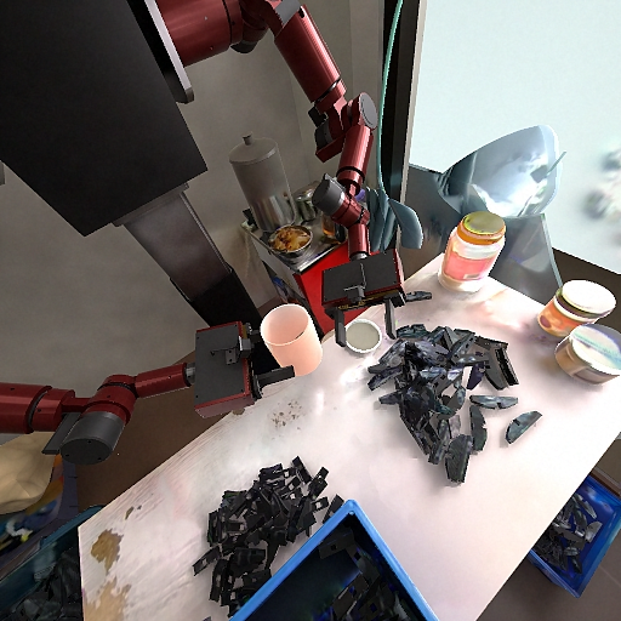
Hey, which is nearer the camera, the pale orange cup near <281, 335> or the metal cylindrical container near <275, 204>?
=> pale orange cup
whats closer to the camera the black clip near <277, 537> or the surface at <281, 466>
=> black clip near <277, 537>
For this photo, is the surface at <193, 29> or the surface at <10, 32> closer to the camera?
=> surface at <10, 32>
